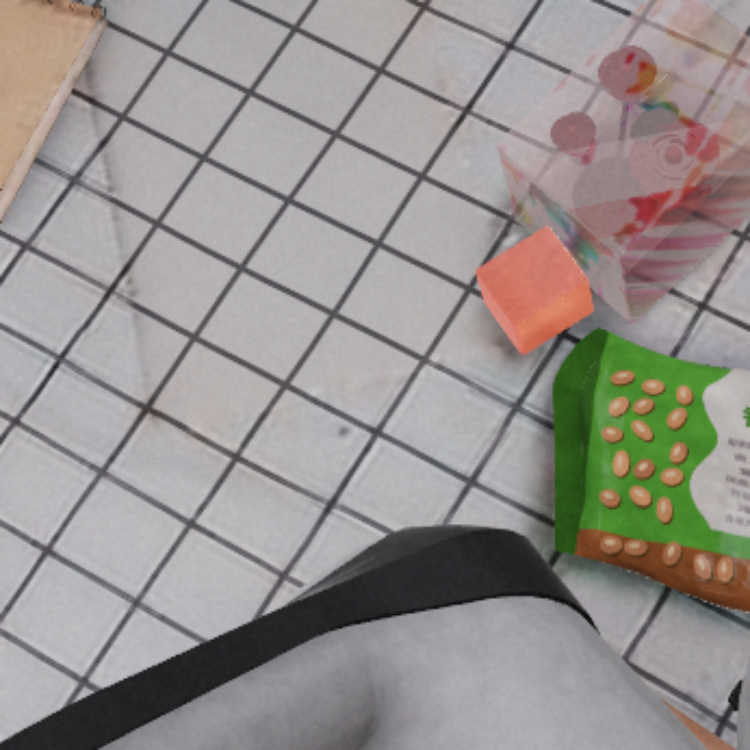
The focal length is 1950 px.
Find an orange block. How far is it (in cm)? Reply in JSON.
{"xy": [558, 295], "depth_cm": 81.9}
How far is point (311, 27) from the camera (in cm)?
92.0
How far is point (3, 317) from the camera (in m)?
0.876
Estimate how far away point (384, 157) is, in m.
0.889
